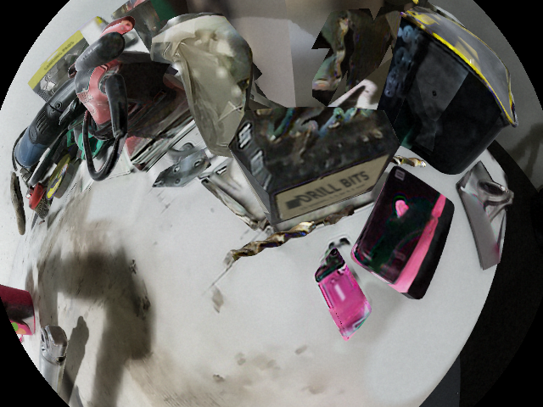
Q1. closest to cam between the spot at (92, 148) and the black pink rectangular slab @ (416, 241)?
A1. The black pink rectangular slab @ (416, 241), by the look of it.

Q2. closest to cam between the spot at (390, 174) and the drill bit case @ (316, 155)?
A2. The drill bit case @ (316, 155), by the look of it.

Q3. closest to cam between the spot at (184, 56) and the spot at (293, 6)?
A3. The spot at (293, 6), by the look of it.

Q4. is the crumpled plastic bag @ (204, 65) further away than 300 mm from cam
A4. no

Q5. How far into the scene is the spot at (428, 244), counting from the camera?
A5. The spot at (428, 244) sits about 106 mm away.

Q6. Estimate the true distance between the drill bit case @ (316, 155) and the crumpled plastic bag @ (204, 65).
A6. Just about 103 mm.

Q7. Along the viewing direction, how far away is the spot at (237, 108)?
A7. Around 135 mm.

